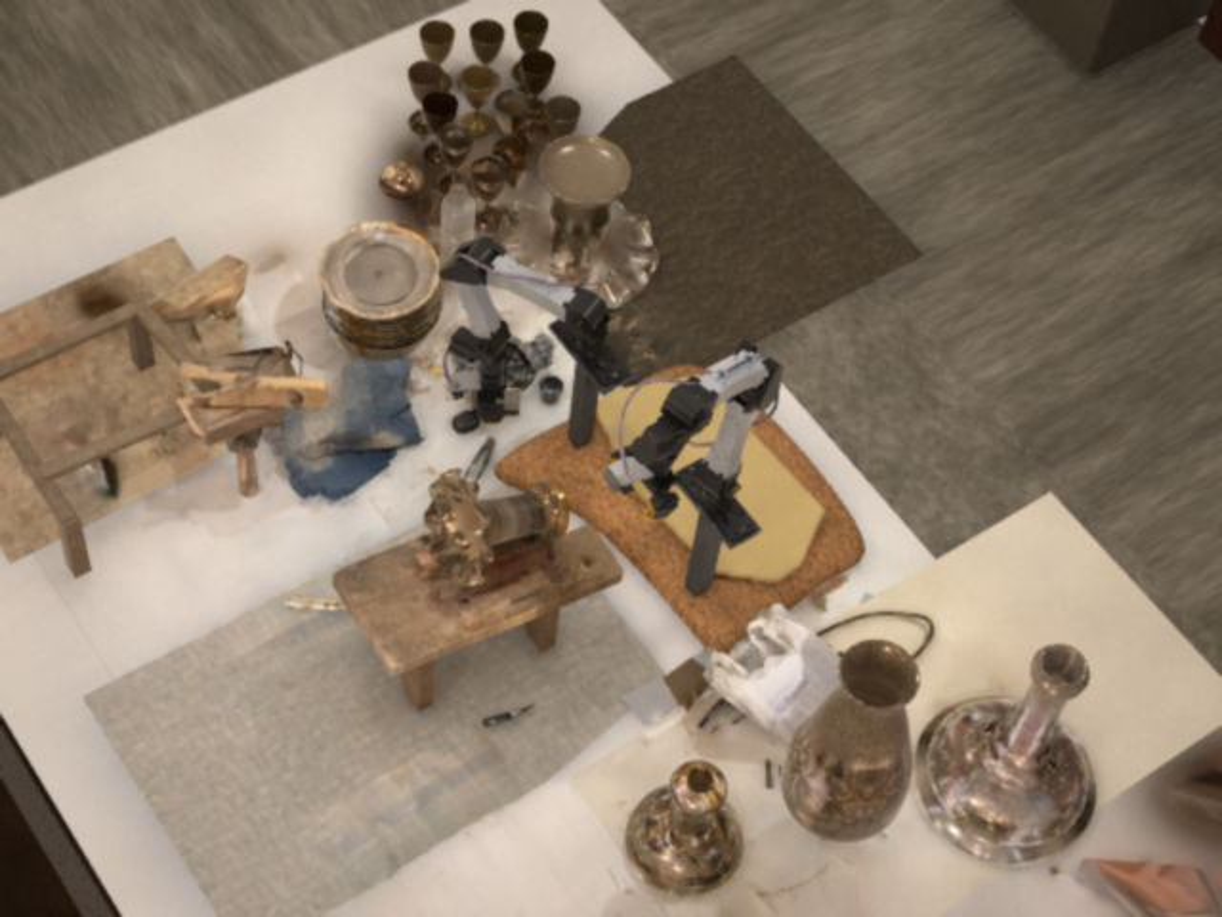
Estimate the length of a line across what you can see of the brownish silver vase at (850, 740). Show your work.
True span ≈ 24.5 cm
Edge pixels: (790, 735), (912, 746)
Span in pixels = √((912 - 790)² + (746 - 735)²) = 122 px
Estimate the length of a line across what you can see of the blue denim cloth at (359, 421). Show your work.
True span ≈ 35.5 cm
Edge pixels: (286, 471), (407, 389)
Span in pixels = √((407 - 286)² + (471 - 389)²) = 146 px
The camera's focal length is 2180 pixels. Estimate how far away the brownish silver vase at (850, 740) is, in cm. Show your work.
Distance = focal length × true span / span in pixels = 2180 × 24.5 / 122 = 437.8 cm
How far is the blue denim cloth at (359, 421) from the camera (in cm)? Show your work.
Distance = focal length × true span / span in pixels = 2180 × 35.5 / 146 = 530.1 cm
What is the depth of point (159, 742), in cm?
452.8
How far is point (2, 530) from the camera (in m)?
4.782
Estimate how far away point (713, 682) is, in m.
4.607
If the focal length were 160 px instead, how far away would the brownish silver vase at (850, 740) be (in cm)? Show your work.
Distance = focal length × true span / span in pixels = 160 × 24.5 / 122 = 32.1 cm
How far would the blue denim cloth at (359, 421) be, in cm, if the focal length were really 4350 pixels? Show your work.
Distance = focal length × true span / span in pixels = 4350 × 35.5 / 146 = 1057.7 cm
